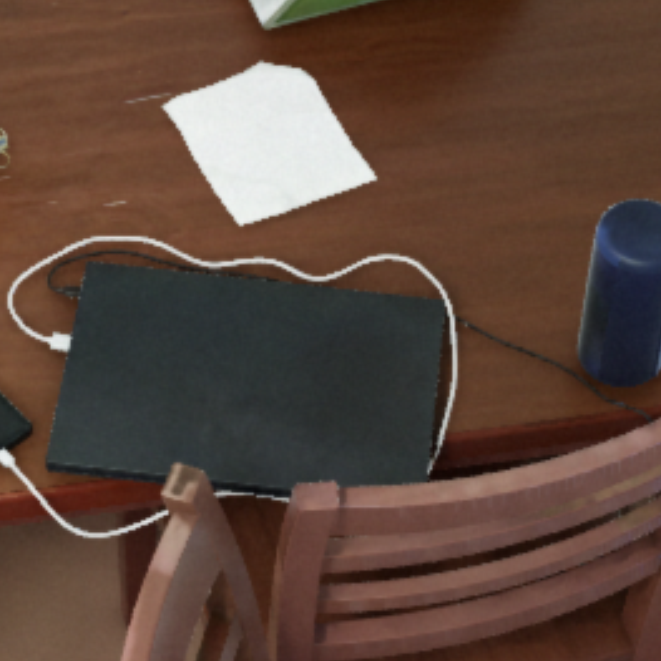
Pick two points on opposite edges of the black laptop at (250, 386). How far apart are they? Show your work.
Real size ≈ 32.5 cm
Edge pixels: (65, 366), (434, 406)
Size in the image = √((434 - 65)² + (406 - 366)²) = 371 px
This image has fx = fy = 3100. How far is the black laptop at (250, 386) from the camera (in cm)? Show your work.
Distance = focal length × real size / size in the image = 3100 × 32.5 / 371 = 271.6 cm
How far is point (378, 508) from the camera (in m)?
2.462
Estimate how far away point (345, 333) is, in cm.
275.9
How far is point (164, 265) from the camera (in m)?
2.831
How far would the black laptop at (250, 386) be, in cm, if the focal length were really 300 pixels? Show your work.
Distance = focal length × real size / size in the image = 300 × 32.5 / 371 = 26.3 cm
